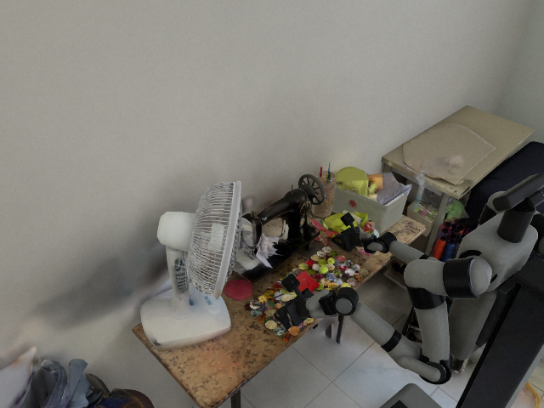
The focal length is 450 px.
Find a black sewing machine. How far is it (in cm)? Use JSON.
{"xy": [291, 207], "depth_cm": 166.8}
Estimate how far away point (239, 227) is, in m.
1.260
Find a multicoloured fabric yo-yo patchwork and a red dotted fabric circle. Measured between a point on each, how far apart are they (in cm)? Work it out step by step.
Multicoloured fabric yo-yo patchwork: at (356, 276), depth ≈ 166.8 cm
Red dotted fabric circle: at (237, 290), depth ≈ 160.7 cm
Offset across the image ≈ 43.8 cm
Depth offset = 166.8 - 160.7 = 6.1 cm
Total distance = √(offset across the image² + depth offset²) = √(43.8² + 6.1²) = 44.2 cm
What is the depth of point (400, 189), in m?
1.880
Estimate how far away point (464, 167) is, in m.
2.151
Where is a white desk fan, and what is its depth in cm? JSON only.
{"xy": [189, 308], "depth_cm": 145.7}
